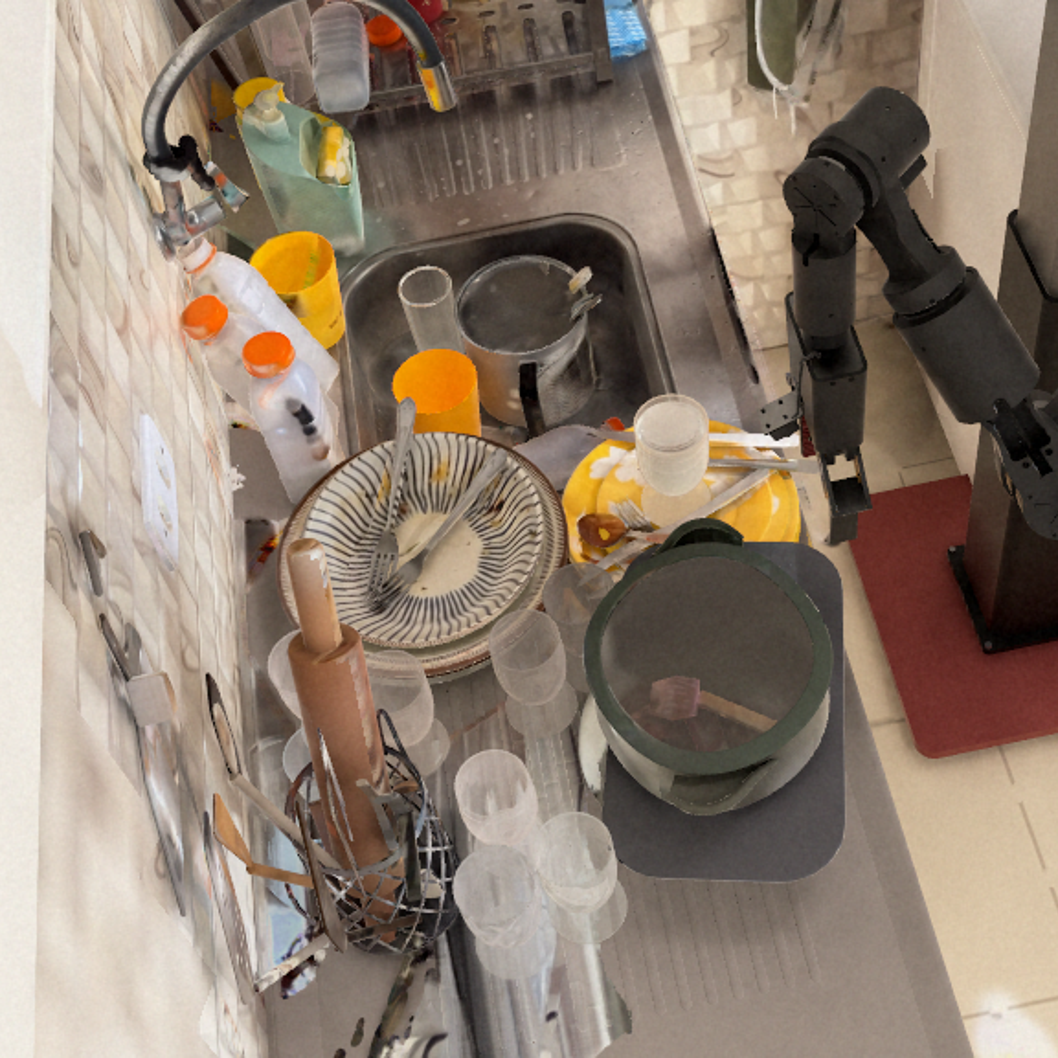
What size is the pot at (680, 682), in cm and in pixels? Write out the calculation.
Real span ≈ 19.6 cm
Opposite edges: (624, 741), (789, 576)
Span in the image = sqrt((789 - 624)^2 + (741 - 576)^2) = 233 px
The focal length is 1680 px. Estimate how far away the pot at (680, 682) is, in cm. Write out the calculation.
Depth = focal length * real span / span in the image = 1680 * 19.6 / 233 = 141.3 cm
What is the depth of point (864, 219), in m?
1.210
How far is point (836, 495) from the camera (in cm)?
136.3
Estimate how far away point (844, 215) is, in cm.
116.1
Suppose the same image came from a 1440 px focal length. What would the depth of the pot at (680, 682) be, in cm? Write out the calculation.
Depth = focal length * real span / span in the image = 1440 * 19.6 / 233 = 121.1 cm
